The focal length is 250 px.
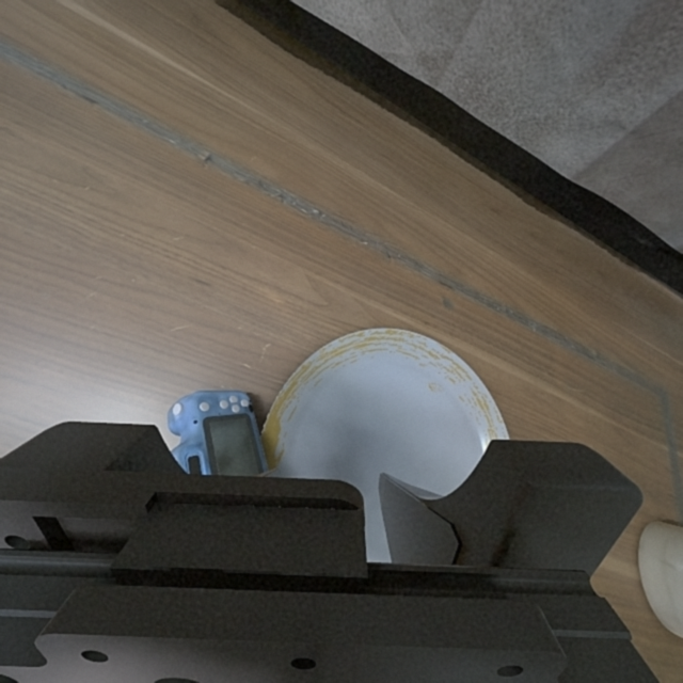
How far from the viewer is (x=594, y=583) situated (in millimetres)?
276

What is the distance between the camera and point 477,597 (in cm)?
3.2

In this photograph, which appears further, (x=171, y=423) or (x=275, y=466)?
(x=275, y=466)

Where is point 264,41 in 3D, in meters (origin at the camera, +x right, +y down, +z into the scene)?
(-0.106, -0.411, 0.348)

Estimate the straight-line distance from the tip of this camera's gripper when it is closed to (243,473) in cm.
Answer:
5.9

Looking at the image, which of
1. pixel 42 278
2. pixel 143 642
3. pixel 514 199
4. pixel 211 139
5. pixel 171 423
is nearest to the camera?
pixel 143 642

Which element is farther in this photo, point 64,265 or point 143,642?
point 64,265

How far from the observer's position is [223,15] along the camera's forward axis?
337mm

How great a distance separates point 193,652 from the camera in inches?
0.94

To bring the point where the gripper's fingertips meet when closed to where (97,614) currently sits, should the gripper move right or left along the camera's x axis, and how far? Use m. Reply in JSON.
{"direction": "left", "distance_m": 0.017}

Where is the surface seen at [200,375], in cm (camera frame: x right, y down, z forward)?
(-11.9, 2.8, 21.3)

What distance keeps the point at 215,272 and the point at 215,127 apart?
0.182 meters

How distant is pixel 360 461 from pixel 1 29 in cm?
52.8

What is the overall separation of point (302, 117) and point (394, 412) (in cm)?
38.4

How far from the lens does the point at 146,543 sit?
3.1 centimetres

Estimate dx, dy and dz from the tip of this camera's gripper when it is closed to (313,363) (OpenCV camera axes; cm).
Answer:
(-1.9, -5.9, 8.3)

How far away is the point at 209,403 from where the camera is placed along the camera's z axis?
0.561 feet

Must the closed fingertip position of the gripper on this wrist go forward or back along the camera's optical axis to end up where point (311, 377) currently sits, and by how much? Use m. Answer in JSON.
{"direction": "forward", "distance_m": 0.083}

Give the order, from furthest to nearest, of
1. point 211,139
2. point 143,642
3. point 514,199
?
point 514,199 > point 211,139 > point 143,642

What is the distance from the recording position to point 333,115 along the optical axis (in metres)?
0.350

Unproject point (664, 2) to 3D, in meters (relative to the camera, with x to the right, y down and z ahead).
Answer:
(0.296, -0.311, 0.233)

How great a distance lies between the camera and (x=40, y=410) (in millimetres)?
176

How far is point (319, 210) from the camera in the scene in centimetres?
29.8

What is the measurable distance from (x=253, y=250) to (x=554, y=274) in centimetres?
45.8

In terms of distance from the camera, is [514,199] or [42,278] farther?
[514,199]

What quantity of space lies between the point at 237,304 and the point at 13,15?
0.360 meters

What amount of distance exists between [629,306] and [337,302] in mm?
548
